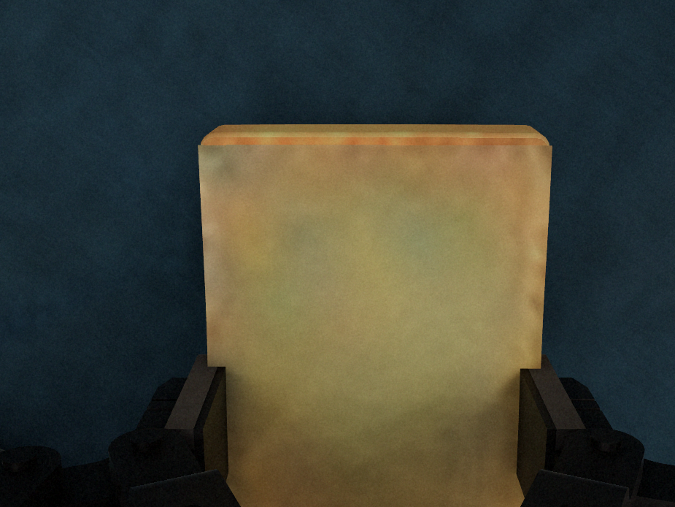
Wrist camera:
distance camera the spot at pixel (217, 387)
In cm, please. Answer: About 16.6cm.
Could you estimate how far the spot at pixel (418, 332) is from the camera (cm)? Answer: The depth is 17.3cm.
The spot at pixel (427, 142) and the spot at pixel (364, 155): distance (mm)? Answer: Just about 12mm.
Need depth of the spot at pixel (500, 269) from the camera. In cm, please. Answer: The depth is 17.1cm.
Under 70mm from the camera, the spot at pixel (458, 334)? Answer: no
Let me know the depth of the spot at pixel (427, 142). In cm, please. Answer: Approximately 16.8cm.
